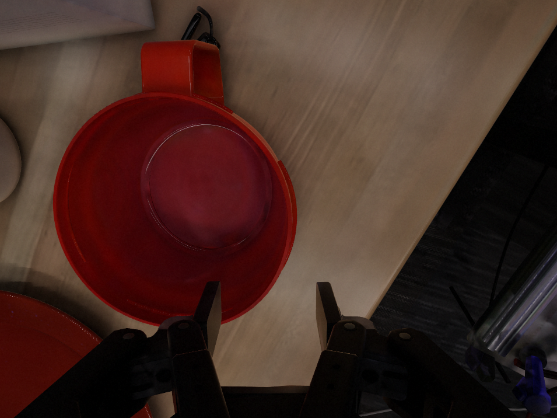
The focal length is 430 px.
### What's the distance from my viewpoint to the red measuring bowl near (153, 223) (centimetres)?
I'd say 32.4cm.

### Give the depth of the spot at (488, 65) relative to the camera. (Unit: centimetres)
Around 27.6cm.

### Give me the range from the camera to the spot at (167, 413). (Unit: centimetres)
37.9cm or so.

